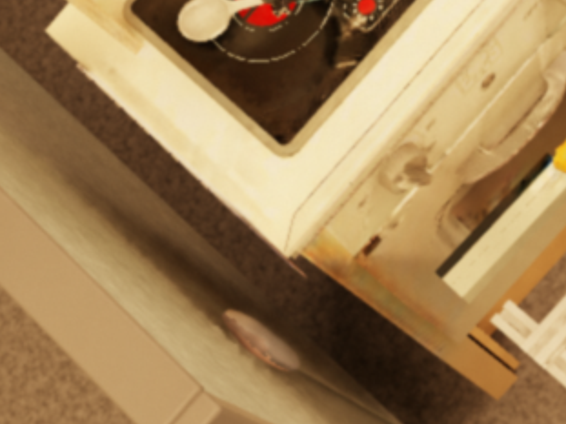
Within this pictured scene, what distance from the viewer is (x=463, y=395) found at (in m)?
1.954

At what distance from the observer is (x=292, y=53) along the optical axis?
1.396 m

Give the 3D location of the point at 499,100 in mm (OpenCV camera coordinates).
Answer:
(164, -84, 1465)

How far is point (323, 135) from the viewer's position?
54.12 inches

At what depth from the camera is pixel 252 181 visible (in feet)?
4.543

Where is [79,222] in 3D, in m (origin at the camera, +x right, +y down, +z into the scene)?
(-0.146, 0.008, 1.354)

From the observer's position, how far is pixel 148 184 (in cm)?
214.8

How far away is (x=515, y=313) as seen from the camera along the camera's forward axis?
130.7 centimetres

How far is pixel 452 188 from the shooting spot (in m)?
1.508

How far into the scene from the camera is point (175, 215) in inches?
81.73
